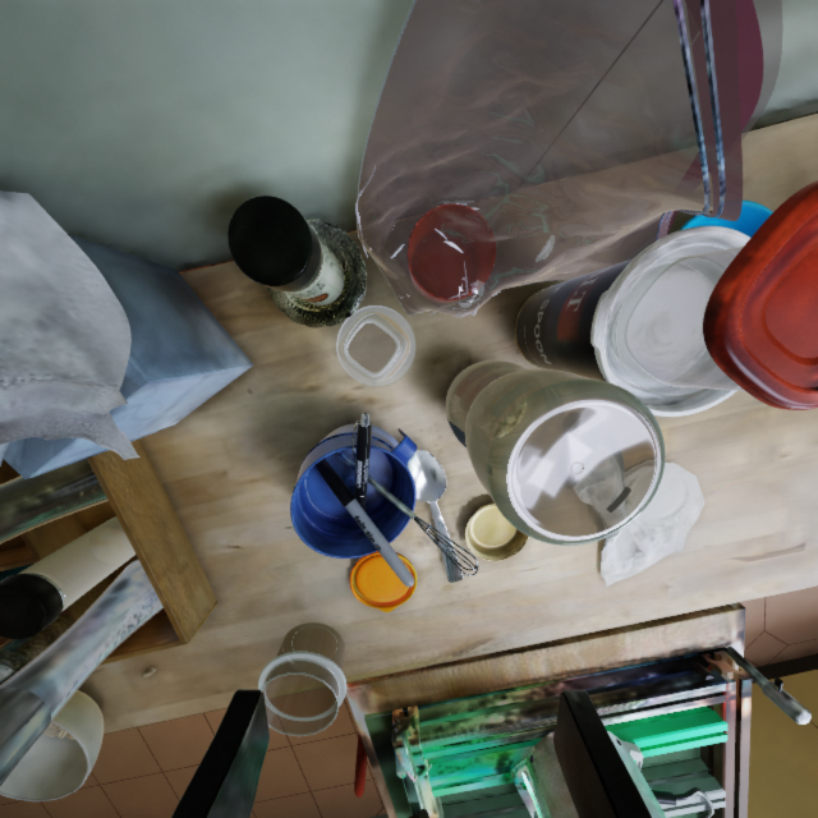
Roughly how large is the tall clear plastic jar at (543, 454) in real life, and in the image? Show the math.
True span ≈ 12.3 cm
Edge pixels: (458, 440), (661, 475)
Apparent span = √((661 - 458)² + (475 - 440)²) = 206 px
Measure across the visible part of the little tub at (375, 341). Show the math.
True span ≈ 7.7 cm
Edge pixels: (347, 374), (403, 318)
Apparent span = √((403 - 347)² + (374 - 318)²) = 79 px
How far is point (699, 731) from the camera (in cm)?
44.4
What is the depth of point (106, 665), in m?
0.39
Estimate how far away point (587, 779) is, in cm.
7.4
